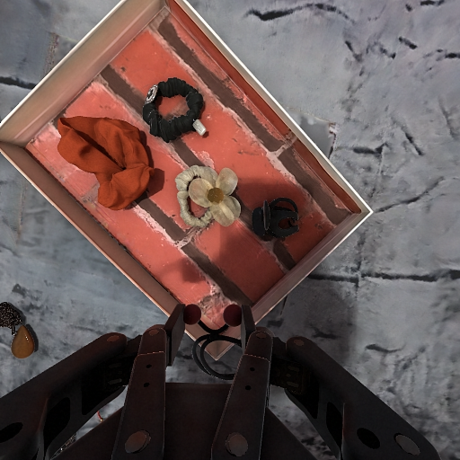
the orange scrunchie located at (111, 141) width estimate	9 cm
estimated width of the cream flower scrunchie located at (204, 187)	6 cm
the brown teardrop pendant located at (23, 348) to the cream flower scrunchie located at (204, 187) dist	29 cm
